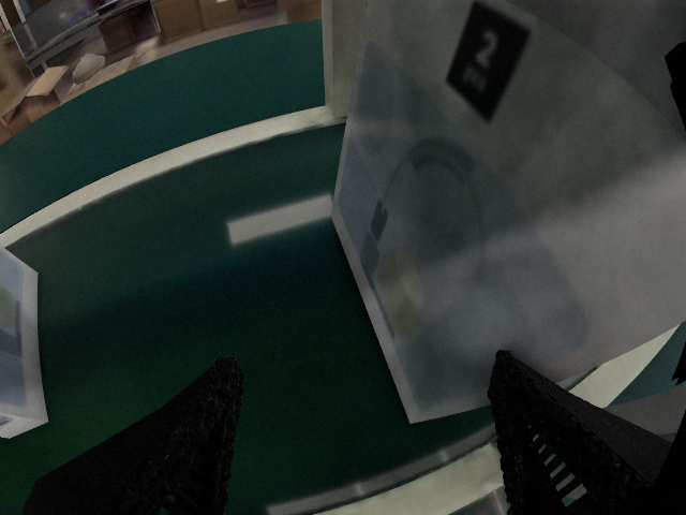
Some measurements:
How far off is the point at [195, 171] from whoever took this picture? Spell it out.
thirteen inches

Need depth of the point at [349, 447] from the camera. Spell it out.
eight inches

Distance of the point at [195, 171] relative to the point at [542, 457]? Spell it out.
fifteen inches

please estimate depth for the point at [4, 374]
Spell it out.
six inches

